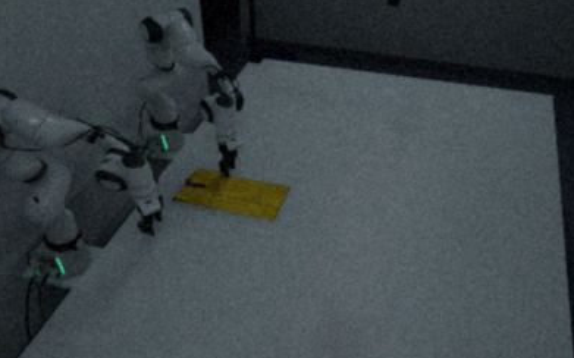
Q: I'd like to know the distance between the shirt @ (248, 197) and the point at (269, 138).
A: 1.4 feet
Q: Which is the closer of the two, the point at (507, 137) or the point at (282, 307)?
A: The point at (282, 307)
Q: I want to know how far the shirt @ (248, 197) is from the camera.
A: 7.5 feet
Q: how far the point at (282, 307) from the point at (84, 251)
A: 2.6 feet
Q: How much further away from here is the point at (269, 138) than the point at (358, 251)?
A: 1.8 feet
Q: How far is it from the point at (110, 184) over to the point at (307, 283)?
A: 2.4 feet
